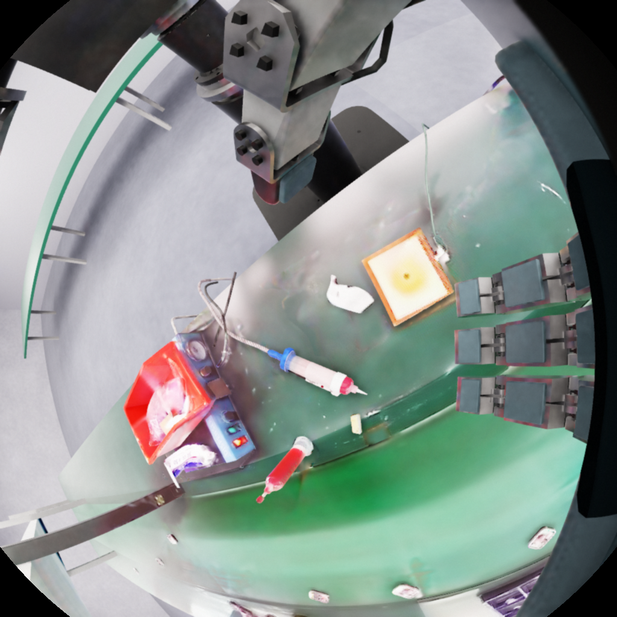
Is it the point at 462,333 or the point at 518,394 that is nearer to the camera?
the point at 518,394

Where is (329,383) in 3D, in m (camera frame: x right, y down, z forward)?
(0.031, 0.108, 0.377)

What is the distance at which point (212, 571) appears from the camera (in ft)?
1.80

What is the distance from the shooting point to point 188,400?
0.40 metres

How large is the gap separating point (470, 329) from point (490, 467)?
1.031ft

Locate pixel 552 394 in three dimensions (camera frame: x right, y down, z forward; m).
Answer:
(0.123, 0.043, 0.091)

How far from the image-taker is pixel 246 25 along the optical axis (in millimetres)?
35

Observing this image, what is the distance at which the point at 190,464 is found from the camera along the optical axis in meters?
0.41

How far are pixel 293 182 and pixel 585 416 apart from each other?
0.16 m

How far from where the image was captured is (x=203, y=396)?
0.39 meters

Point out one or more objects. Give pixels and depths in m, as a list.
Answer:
- glue dispenser syringe (296,364): 0.402 m
- white crumpled tissue (344,294): 0.386 m
- red plastic crate (159,366): 0.434 m
- square orange-bordered slab (410,275): 0.343 m
- red capped dispenser (288,464): 0.351 m

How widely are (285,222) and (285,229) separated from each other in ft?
0.08

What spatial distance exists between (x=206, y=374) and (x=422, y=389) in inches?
14.39

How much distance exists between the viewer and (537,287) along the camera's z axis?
105mm

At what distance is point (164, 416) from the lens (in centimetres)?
44.9

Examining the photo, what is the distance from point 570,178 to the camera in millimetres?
27

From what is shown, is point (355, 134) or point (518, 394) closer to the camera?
point (518, 394)

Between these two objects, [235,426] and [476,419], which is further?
[235,426]
